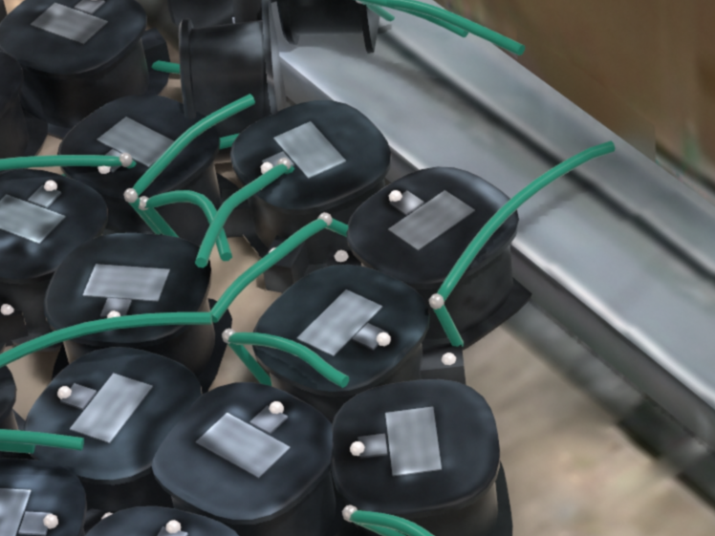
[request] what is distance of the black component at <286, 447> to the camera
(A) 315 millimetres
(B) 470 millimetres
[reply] (B) 470 millimetres
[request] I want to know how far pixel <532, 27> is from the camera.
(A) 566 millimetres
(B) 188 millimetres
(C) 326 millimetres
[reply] (A) 566 millimetres
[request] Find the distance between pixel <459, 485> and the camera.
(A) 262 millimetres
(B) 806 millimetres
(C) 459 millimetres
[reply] (C) 459 millimetres
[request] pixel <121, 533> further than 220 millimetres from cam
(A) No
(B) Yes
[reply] (B) Yes
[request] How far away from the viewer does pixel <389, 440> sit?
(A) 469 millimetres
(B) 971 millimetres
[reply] (A) 469 millimetres
